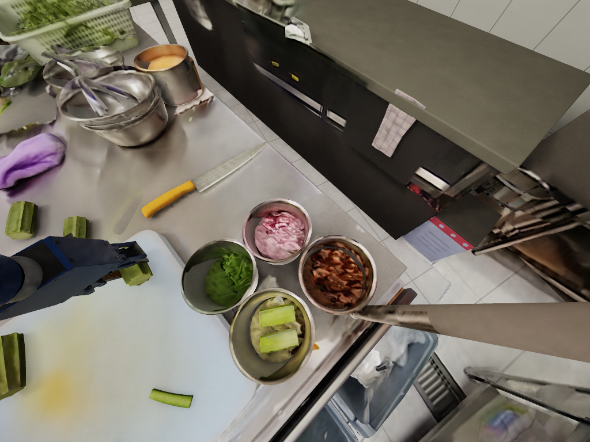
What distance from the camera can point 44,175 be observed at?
51.3 cm

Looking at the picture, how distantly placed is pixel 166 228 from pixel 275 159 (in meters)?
0.326

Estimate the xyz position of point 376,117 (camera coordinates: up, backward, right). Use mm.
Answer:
(480, -887, 379)

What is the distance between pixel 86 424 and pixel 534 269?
6.175 feet

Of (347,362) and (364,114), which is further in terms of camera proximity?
(364,114)

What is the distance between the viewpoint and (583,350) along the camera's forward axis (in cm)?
7.4

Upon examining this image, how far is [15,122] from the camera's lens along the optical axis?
0.596 meters

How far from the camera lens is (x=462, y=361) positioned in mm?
1049

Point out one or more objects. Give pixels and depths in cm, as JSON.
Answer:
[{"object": "knife", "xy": [201, 181], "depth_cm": 49.5}, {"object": "green gourd segment", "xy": [140, 275], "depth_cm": 34.0}, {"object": "steel container", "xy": [264, 377], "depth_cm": 27.4}]

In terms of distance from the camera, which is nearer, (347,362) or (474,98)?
(347,362)

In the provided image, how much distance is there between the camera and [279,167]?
52.8cm

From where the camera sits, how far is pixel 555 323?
8.1 cm

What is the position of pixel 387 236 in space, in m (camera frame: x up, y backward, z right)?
(-0.112, -1.344, 0.651)

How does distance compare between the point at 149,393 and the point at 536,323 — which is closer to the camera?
the point at 536,323

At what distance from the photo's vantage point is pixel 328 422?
2.260 ft

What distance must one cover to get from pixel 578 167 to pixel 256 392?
1328 millimetres

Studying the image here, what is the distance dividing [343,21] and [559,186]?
48.69 inches

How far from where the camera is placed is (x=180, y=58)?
598 millimetres
